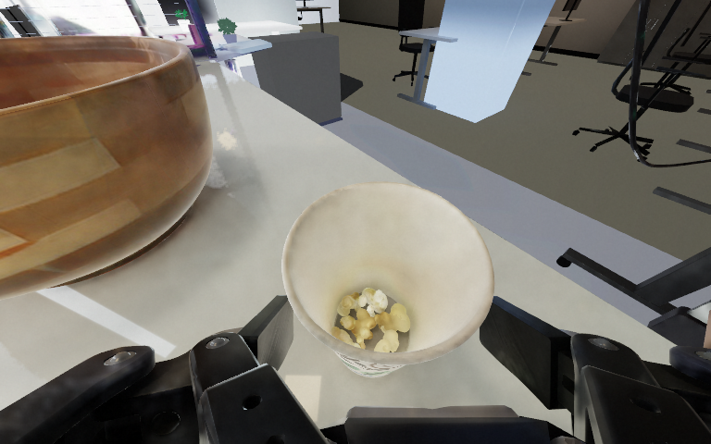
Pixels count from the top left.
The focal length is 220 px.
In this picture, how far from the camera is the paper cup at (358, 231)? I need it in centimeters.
13.9
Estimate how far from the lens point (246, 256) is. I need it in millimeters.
220
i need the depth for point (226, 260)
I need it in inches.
8.5
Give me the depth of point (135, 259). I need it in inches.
8.5
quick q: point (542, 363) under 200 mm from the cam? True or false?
True
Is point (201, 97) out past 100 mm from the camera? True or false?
True
